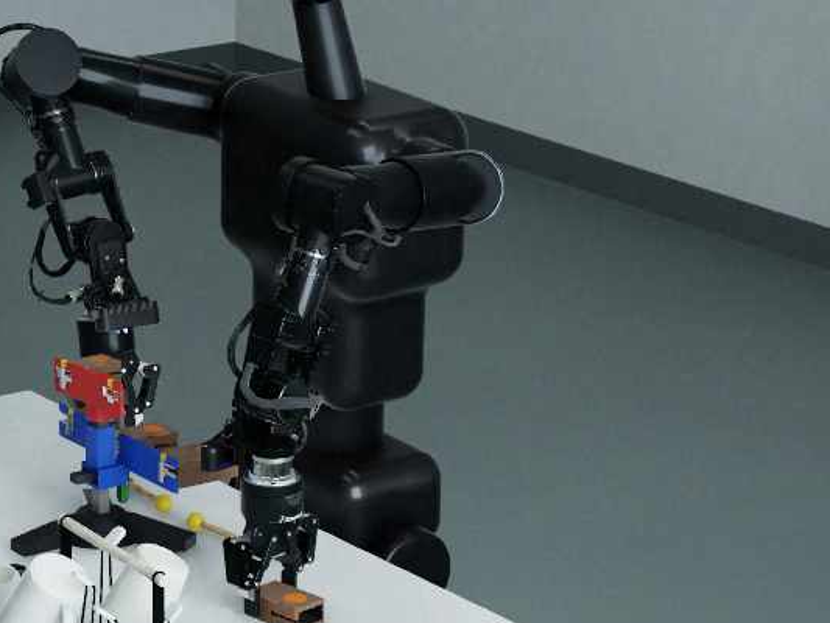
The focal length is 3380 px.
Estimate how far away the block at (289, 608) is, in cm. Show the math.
Actual size ≈ 8.1 cm
Endpoints: (260, 597), (323, 621)
Size in pixels = √((323 − 260)² + (621 − 597)²) = 67 px
Distance from the camera = focal length × actual size / size in pixels = 3380 × 8.1 / 67 = 408.6 cm
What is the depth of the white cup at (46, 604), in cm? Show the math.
Actual size ≈ 7.8 cm
Endpoints: (14, 588), (76, 619)
Size in pixels = √((76 − 14)² + (619 − 588)²) = 69 px
Distance from the camera = focal length × actual size / size in pixels = 3380 × 7.8 / 69 = 382.1 cm
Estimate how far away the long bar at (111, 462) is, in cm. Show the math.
Actual size ≈ 7.7 cm
Endpoints: (98, 489), (125, 434)
Size in pixels = √((125 − 98)² + (489 − 434)²) = 61 px
Distance from the camera = focal length × actual size / size in pixels = 3380 × 7.7 / 61 = 426.7 cm
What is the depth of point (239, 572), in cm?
398.6
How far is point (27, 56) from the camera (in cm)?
435.7
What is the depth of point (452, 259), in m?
4.28
